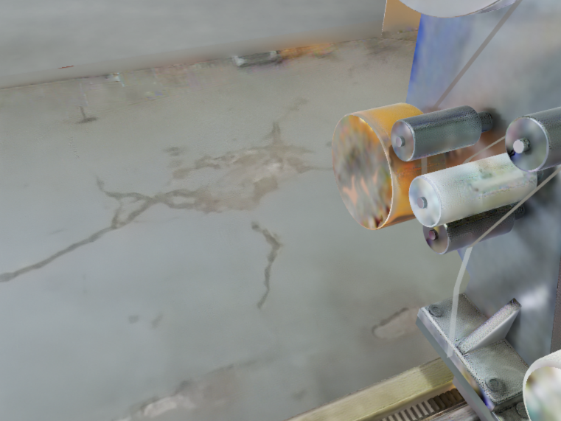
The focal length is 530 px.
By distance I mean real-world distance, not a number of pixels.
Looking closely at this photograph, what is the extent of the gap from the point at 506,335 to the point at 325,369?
2.974ft

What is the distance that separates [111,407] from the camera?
1.22 metres

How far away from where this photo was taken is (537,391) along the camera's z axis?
0.930 feet

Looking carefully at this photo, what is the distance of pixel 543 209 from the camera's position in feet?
1.26

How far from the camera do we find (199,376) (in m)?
1.29

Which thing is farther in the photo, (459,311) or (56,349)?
(56,349)

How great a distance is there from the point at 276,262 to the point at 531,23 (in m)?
1.26

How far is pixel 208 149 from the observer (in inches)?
78.59

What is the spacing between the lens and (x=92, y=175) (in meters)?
1.86

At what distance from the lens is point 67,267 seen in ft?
5.04

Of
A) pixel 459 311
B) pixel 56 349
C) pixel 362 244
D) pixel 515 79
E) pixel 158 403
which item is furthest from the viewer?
pixel 362 244

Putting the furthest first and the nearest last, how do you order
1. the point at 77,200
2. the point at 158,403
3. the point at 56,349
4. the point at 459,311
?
1. the point at 77,200
2. the point at 56,349
3. the point at 158,403
4. the point at 459,311

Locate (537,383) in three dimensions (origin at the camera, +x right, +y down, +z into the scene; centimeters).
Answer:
(13.6, 9.1, 28.2)

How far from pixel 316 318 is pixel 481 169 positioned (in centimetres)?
112.1

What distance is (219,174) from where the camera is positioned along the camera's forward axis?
188.4 cm

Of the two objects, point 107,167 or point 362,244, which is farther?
point 107,167

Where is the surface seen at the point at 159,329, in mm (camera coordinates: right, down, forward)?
(-314, 310, 1384)

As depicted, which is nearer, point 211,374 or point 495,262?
point 495,262

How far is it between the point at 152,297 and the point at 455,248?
3.948 feet

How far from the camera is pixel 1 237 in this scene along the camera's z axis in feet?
5.31

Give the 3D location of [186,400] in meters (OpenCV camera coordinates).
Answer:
(-0.218, 0.443, 1.240)

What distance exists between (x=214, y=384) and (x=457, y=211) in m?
1.05

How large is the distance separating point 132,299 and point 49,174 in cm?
67.2
